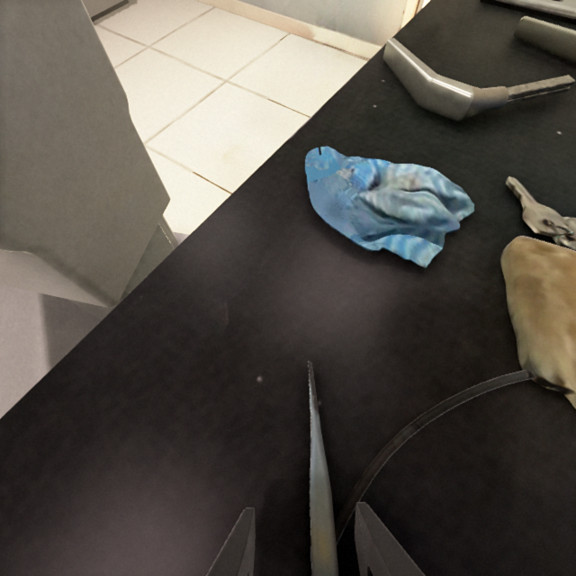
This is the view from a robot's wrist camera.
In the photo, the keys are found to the right of the gripper.
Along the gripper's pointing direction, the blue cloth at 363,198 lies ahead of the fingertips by 8.7 centimeters.
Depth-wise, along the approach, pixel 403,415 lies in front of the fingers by 2.9 centimeters.
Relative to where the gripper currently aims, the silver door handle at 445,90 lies 9.5 centimeters right and 18.1 centimeters up.
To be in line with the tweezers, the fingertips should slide 0.5 centimeters right.
